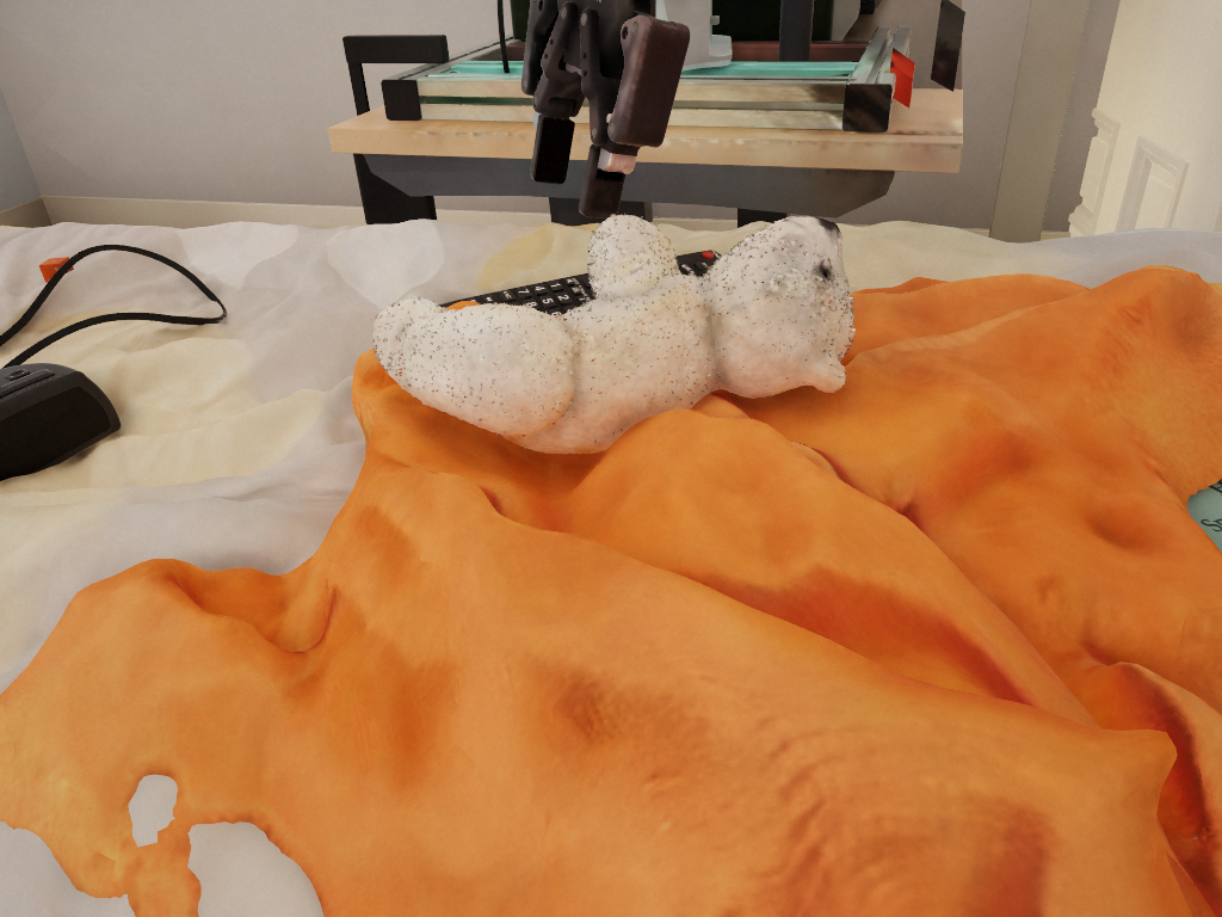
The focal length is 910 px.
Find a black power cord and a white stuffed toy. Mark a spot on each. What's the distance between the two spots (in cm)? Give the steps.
Black power cord: pixel (181, 320), depth: about 58.2 cm
White stuffed toy: pixel (541, 397), depth: about 32.7 cm
Difference in the image plane: about 25.9 cm
Depth difference = 58.2 - 32.7 = 25.5 cm
Straight-line distance = sqrt(difference in the image plane^2 + depth difference^2) = sqrt(25.9^2 + 25.5^2) = 36.3 cm
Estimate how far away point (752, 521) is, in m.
0.275
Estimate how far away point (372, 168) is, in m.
0.953
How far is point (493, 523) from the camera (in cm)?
25.0
